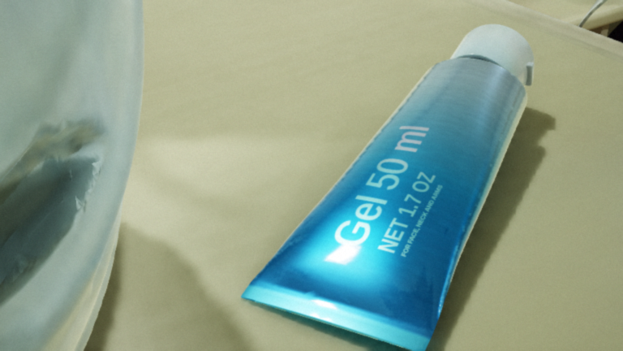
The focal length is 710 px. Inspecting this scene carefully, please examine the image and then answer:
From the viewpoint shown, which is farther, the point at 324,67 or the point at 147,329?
the point at 324,67

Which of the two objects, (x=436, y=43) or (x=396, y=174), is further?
(x=436, y=43)

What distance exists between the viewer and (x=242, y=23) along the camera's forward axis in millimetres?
378

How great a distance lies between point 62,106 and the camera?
0.310ft

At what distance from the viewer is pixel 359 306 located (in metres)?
0.18

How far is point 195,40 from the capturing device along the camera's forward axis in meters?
0.36

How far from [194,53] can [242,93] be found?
0.06 meters

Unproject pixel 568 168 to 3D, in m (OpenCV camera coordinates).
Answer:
(0.090, -0.002, 0.246)

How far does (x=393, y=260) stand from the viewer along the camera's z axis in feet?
0.63

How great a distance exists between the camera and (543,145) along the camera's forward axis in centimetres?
26.0

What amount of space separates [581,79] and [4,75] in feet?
0.89

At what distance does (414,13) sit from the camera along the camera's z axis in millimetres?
381

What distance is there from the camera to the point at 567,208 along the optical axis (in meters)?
0.23

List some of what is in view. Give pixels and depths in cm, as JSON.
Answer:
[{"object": "blue tube", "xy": [461, 113], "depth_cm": 23.2}]

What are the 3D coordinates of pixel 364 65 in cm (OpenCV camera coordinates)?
(2.5, -5.1, 32.6)

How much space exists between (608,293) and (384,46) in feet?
0.60

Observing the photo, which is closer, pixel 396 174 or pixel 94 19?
pixel 94 19

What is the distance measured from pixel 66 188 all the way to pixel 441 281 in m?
0.11
